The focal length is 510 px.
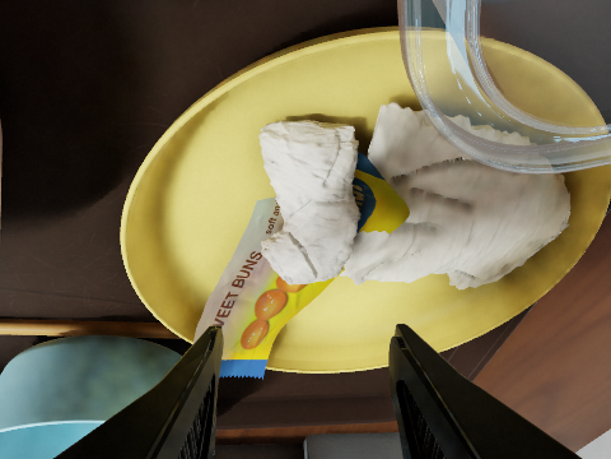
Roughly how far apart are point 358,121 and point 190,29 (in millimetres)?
63

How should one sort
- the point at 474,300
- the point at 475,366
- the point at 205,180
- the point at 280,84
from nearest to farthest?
the point at 280,84, the point at 205,180, the point at 474,300, the point at 475,366

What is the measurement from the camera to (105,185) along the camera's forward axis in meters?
0.189

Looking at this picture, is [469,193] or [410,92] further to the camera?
[469,193]

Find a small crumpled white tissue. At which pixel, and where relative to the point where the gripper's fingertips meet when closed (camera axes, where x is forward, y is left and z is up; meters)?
(323, 200), offset (0.040, -0.008, 0.042)

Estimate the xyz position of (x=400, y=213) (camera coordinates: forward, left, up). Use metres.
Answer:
(0.191, -0.036, 0.006)

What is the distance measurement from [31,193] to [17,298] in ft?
0.235

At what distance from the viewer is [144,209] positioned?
7.34 inches

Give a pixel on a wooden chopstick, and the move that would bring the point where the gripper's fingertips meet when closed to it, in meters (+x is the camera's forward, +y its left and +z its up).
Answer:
(82,328), offset (0.106, 0.108, -0.017)

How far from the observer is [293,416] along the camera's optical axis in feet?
1.107

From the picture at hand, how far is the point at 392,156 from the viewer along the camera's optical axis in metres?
0.179

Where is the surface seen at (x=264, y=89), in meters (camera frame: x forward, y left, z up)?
(0.163, 0.013, 0.045)

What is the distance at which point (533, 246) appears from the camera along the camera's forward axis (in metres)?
0.214

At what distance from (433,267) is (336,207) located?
6.6cm

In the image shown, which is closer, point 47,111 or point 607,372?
point 47,111

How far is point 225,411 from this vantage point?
1.085 ft

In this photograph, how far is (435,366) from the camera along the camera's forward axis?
0.373 ft

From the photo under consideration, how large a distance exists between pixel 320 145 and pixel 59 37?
8.5 centimetres

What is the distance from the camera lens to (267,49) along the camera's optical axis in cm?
15.7
